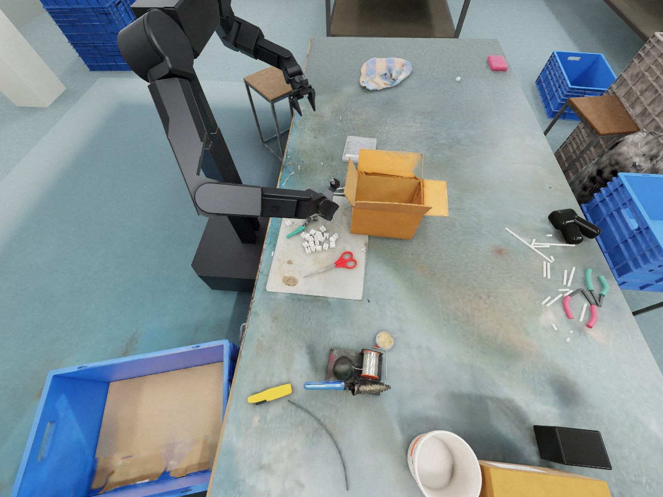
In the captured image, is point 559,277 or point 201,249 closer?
point 559,277

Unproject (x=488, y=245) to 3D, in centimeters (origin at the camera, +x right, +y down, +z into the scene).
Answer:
(58.0, -1.1, 102.4)

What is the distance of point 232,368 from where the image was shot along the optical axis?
1.050m

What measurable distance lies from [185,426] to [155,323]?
2.537 ft

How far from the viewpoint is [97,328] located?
1688 mm

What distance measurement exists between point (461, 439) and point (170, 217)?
88.20 inches

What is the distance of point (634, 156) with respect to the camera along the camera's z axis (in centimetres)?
130.9

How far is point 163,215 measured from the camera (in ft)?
6.977

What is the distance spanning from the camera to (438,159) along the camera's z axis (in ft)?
4.138

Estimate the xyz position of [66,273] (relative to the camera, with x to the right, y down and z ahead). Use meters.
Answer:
(-1.794, 0.174, 1.886)

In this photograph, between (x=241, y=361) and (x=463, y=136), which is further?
(x=463, y=136)

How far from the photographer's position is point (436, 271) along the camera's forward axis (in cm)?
97.3

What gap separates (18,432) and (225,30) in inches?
85.49

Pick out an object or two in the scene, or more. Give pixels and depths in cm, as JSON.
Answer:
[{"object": "blue handled soldering iron", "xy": [315, 386], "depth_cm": 67.6}, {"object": "plaid cloth", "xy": [388, 69], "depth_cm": 162.5}, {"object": "white plastic bucket", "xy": [447, 471], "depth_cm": 68.2}, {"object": "cardboard box", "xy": [397, 206], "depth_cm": 85.8}, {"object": "black soldering iron stand", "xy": [340, 362], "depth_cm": 82.2}]

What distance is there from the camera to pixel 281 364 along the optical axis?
826mm

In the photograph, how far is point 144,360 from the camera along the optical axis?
104.4 cm

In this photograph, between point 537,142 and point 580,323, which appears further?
point 537,142

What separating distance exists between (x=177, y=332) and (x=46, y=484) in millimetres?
798
